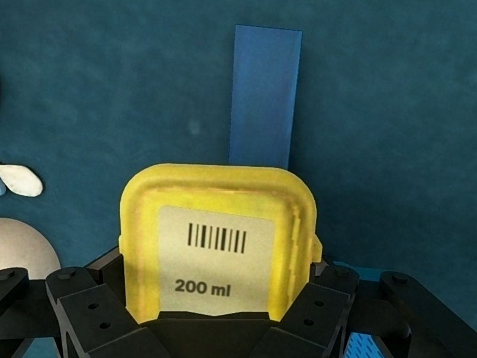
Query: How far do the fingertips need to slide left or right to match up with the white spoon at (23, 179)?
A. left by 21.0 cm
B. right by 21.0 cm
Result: A
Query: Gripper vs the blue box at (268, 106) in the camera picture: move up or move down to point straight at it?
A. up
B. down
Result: A
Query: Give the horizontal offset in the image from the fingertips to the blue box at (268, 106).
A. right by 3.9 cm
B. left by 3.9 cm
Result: A
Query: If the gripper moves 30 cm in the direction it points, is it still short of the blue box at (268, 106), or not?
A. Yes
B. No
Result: B
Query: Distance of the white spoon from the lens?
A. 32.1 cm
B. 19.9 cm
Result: A
